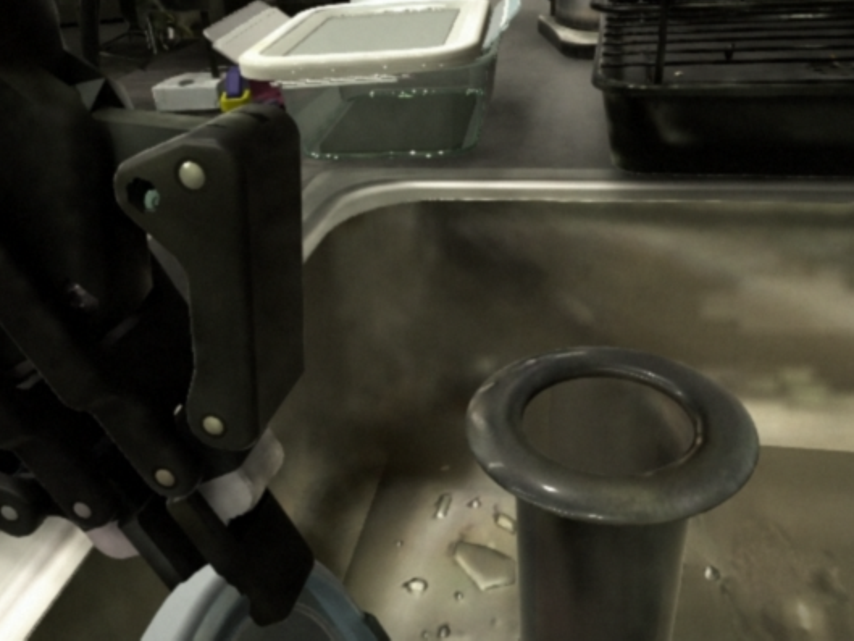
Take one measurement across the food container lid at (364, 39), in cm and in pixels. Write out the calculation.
Real span ≈ 15.7 cm
Edges: (213, 47), (500, 33)
Span in pixels = √((500 - 213)² + (47 - 33)²) = 287 px
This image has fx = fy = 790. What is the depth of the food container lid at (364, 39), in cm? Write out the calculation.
Distance = focal length · real span / span in pixels = 790 · 15.7 / 287 = 43.2 cm
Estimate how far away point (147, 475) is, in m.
0.16
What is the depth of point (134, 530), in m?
0.17
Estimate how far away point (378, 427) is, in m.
0.43
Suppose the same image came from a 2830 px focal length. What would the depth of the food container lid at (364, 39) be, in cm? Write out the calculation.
Distance = focal length · real span / span in pixels = 2830 · 15.7 / 287 = 154.8 cm
